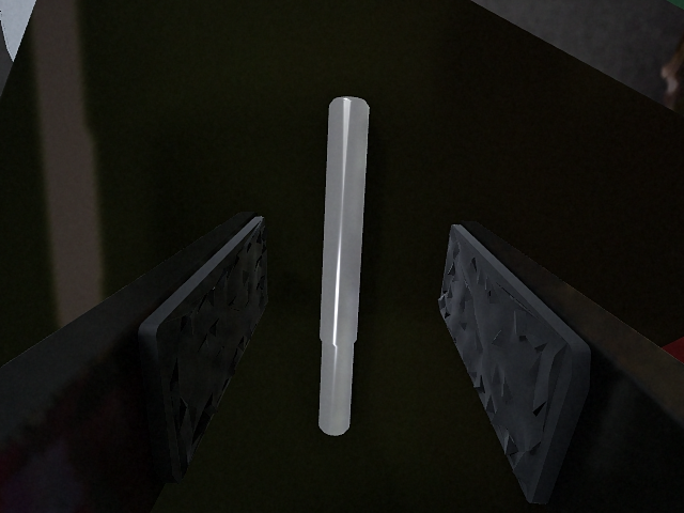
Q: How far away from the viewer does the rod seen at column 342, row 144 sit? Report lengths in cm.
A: 8.7
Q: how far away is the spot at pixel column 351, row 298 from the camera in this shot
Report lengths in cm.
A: 9.3
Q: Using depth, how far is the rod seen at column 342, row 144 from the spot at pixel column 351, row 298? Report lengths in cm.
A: 3.7
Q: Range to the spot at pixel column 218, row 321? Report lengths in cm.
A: 5.7
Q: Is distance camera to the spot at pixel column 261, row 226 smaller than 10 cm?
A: yes
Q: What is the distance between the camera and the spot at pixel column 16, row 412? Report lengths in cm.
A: 2.7
